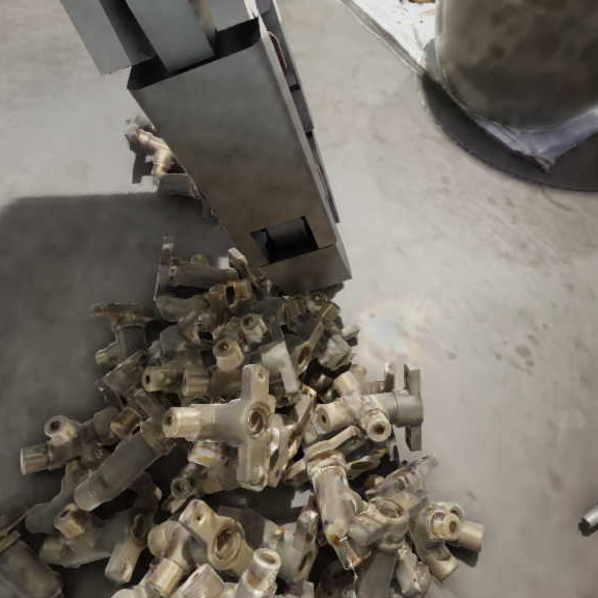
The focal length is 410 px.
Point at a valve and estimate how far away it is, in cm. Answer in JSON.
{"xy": [343, 413], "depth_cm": 16.2}
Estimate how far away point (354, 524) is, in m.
0.131
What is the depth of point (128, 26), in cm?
9.5
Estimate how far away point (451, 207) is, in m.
0.296
